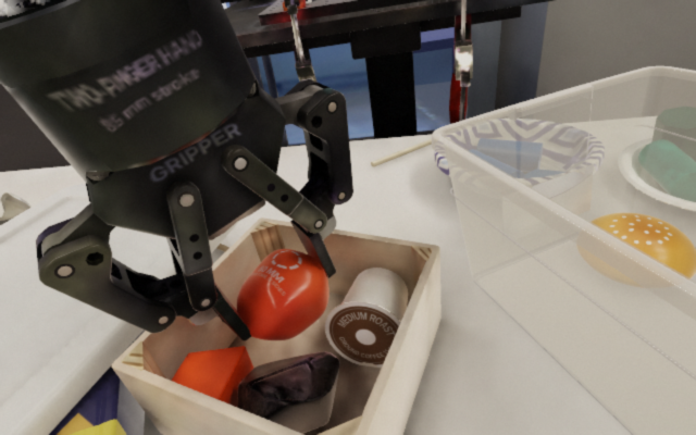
breadth of the red toy located at 283,299: 5.1 cm
farther target (the red toy located at 283,299, the chopstick located at 387,157): the chopstick
point-to-point distance the red toy located at 283,299–the chopstick located at 387,157: 29.8 cm
